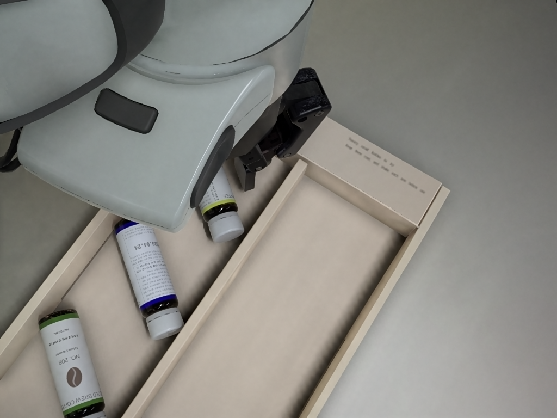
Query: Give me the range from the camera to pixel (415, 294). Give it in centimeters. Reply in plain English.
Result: 43.9 centimetres from the camera.
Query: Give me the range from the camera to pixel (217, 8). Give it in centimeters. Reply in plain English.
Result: 19.1 centimetres from the camera.
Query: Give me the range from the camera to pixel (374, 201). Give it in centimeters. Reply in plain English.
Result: 43.2 centimetres from the camera.
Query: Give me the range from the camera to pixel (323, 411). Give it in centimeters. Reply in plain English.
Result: 40.9 centimetres from the camera.
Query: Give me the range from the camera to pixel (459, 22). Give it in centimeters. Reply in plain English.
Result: 51.6 centimetres from the camera.
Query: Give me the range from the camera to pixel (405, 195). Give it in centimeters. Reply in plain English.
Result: 43.2 centimetres from the camera.
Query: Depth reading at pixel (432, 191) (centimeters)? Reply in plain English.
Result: About 43.4 centimetres.
